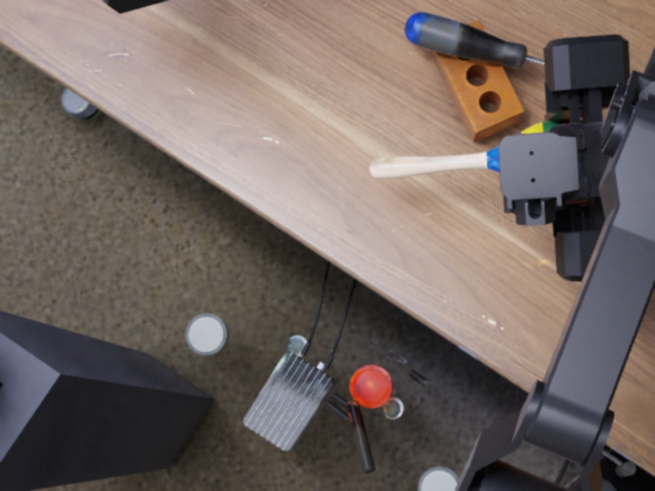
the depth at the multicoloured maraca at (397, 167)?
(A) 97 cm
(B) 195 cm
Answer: A
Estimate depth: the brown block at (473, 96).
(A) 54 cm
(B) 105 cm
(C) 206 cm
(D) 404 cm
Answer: B
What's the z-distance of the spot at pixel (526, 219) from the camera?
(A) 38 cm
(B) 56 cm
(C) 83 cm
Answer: C
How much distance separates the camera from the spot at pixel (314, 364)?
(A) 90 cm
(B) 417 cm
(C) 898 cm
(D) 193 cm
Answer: D
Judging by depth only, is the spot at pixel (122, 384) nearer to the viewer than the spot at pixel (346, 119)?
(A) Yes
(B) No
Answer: B
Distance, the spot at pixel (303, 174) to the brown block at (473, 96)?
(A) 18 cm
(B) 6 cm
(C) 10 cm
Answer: A
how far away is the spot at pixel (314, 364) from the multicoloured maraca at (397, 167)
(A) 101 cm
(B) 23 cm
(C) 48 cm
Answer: A
